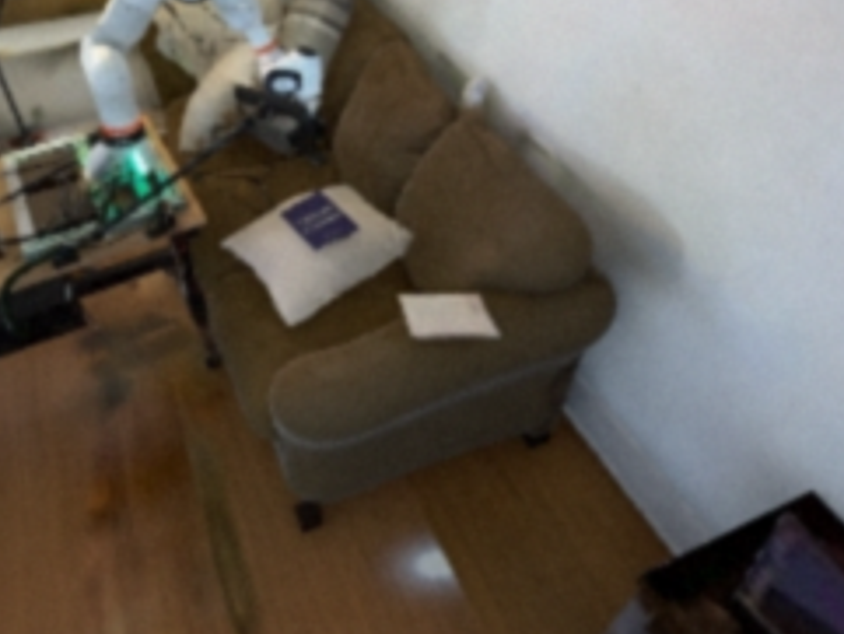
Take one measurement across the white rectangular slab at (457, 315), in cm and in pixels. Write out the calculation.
Real size ≈ 19.4 cm
Endpoints: (407, 315), (490, 315)
Size in pixels = 490 - 407 = 83 px
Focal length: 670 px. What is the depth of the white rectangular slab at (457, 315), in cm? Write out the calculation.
Distance from the camera = focal length * real size / size in pixels = 670 * 19.4 / 83 = 156.6 cm
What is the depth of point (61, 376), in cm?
244.6
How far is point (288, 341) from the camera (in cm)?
187.2
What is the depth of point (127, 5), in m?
1.71
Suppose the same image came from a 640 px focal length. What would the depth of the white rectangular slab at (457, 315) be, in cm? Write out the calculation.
Distance from the camera = focal length * real size / size in pixels = 640 * 19.4 / 83 = 149.6 cm
